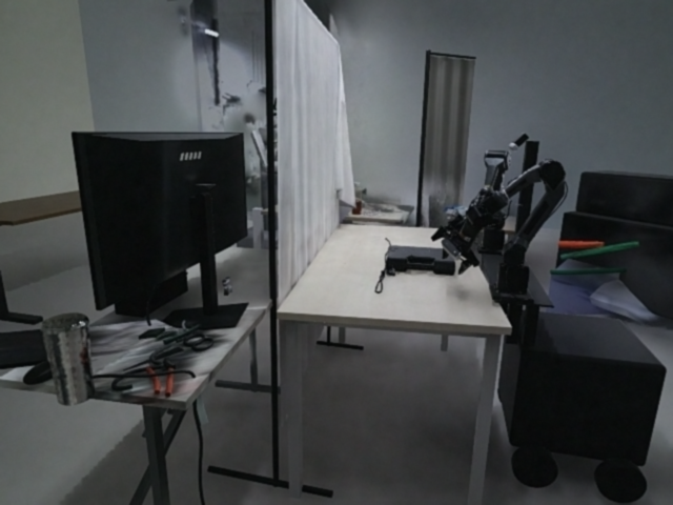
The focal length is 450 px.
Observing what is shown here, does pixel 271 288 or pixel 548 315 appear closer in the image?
pixel 271 288

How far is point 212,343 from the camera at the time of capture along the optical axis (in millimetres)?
1148

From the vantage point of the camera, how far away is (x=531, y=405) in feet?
5.429

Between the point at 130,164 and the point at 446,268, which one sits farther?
the point at 446,268

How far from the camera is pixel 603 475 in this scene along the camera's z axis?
5.249 feet

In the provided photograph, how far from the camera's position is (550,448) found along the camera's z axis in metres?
1.679

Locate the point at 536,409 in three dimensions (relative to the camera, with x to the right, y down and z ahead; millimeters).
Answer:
(744, 584, 1654)

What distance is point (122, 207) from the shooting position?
0.997 m

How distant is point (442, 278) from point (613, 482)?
0.939 m

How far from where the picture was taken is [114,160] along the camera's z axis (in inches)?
37.90

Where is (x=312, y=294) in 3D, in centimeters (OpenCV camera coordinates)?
(-8.2, 14.3, 153.6)

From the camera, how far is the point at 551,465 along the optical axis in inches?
64.43

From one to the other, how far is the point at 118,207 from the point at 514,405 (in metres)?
1.509

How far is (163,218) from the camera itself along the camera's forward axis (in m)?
1.132

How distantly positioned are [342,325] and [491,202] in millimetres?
616

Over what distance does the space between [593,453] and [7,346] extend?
1.916 metres

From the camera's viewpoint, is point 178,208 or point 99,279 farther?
point 178,208
